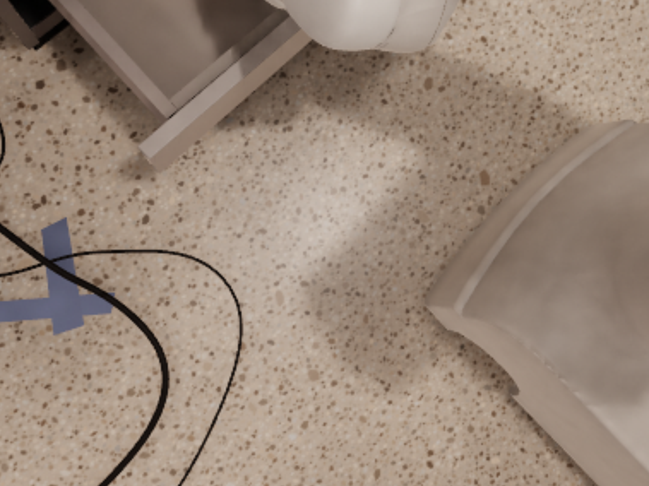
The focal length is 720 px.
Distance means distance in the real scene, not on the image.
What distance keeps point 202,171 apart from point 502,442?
0.569 m

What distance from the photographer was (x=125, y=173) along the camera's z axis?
949 millimetres

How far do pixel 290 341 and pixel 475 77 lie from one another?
18.09 inches

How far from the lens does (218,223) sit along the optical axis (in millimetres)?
969

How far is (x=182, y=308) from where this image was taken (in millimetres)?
960

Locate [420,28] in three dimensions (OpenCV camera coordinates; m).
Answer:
(0.076, -0.171, 0.565)

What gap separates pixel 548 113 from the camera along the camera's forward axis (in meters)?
1.052

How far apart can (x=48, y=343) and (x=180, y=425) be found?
0.646ft

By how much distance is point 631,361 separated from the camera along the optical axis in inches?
31.82

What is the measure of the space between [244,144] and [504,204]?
37.3cm

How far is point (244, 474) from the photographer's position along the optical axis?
97.3 cm

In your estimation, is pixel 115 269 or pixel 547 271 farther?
pixel 115 269

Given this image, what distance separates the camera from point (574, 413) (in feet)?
2.837

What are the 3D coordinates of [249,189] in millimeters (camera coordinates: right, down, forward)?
(-101, -73, 976)

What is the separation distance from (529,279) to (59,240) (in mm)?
587

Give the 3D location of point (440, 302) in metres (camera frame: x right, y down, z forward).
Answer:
(0.156, 0.079, 0.962)

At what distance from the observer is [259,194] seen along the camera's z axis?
3.210ft

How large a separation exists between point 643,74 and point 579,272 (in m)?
0.450

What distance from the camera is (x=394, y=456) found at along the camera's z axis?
100.8cm
